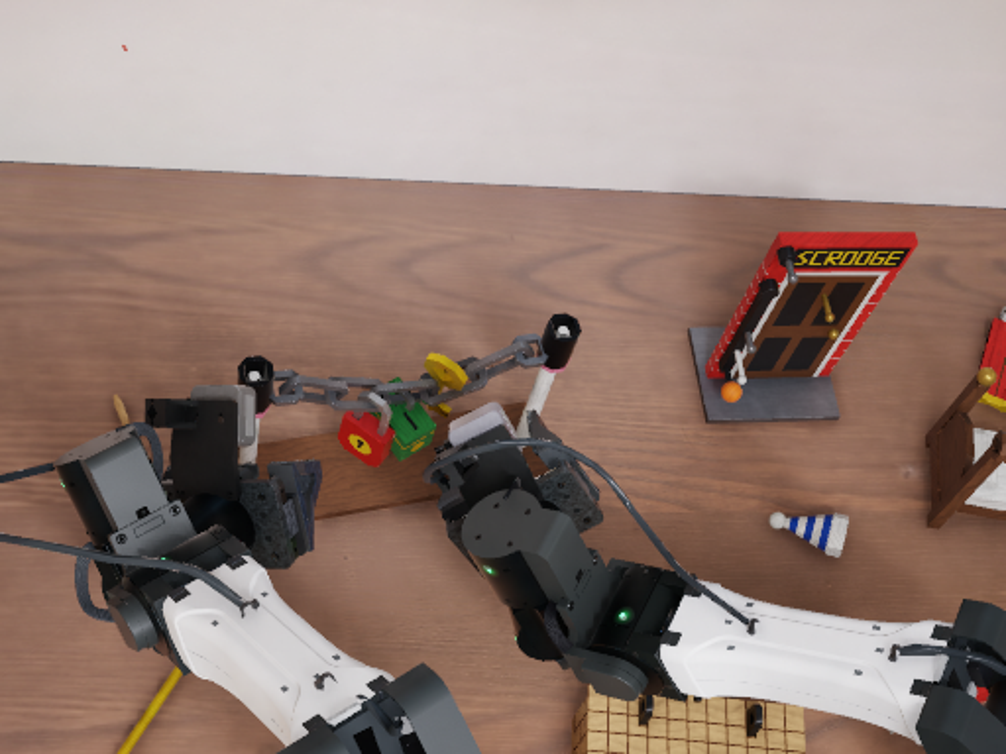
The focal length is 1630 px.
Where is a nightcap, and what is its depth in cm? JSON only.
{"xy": [830, 538], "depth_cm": 142.9}
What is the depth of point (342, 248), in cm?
153.0
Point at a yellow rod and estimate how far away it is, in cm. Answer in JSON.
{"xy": [158, 703], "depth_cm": 127.1}
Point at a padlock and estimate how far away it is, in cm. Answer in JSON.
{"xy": [360, 440], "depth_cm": 133.0}
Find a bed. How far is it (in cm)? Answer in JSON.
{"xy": [973, 466], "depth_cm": 140.3}
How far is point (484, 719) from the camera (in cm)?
132.3
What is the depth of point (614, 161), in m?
1.582
